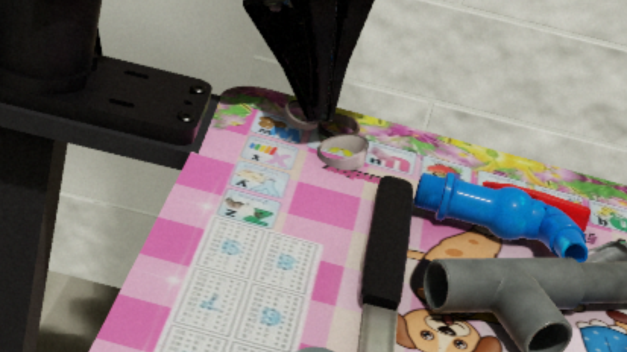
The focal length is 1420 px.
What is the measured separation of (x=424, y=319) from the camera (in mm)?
695

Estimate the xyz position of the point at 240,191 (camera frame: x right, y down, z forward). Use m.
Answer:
(-0.039, 0.009, 0.765)

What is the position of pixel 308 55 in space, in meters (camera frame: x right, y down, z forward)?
(-0.003, -0.068, 0.805)

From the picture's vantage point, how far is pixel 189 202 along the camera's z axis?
0.74 metres

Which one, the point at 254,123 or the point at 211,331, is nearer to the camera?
the point at 211,331

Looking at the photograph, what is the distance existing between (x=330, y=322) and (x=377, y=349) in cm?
3.0

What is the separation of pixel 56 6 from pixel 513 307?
0.29 metres

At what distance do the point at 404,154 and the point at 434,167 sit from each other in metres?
0.02

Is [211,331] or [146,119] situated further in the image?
[146,119]

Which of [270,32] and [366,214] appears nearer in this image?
[366,214]

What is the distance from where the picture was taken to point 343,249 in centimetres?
73.6

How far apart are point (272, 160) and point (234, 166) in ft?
0.09

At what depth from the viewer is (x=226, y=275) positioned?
2.269ft

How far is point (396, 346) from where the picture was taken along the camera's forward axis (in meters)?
0.67

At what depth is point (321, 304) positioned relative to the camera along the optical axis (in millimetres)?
687

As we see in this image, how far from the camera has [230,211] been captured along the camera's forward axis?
74.4 centimetres

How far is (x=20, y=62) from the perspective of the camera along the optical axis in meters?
0.79

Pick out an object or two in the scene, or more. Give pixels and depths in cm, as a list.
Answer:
- gray pipe ring [360, 144]: 82.6 cm
- hacksaw blade [381, 322]: 67.8 cm
- blue tap [533, 213]: 76.8 cm
